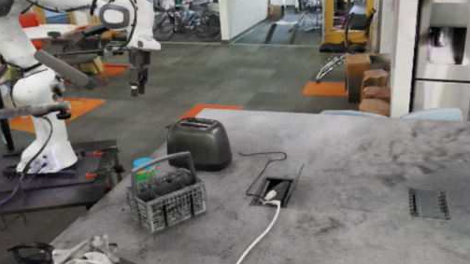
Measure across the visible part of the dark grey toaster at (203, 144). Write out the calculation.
Real size ~ 26.0 cm
Edges: (167, 144), (229, 144)
Size in the image = 229 - 167 = 62 px
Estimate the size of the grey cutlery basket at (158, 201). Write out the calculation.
Real size ~ 24.6 cm
Edges: (129, 206), (198, 177)
Size in the image = sqrt((198 - 129)**2 + (206 - 177)**2) = 75 px
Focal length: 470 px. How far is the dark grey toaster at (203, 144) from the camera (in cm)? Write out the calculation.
Distance = focal length * real size / size in the image = 470 * 26.0 / 62 = 197.1 cm
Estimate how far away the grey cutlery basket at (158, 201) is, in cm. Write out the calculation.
Distance = focal length * real size / size in the image = 470 * 24.6 / 75 = 154.2 cm
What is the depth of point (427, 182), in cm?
181.3
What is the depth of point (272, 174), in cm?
189.4
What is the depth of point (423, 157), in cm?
202.7
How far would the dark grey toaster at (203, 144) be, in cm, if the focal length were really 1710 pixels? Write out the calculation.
Distance = focal length * real size / size in the image = 1710 * 26.0 / 62 = 717.1 cm
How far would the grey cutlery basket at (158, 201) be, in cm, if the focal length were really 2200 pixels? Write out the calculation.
Distance = focal length * real size / size in the image = 2200 * 24.6 / 75 = 721.6 cm
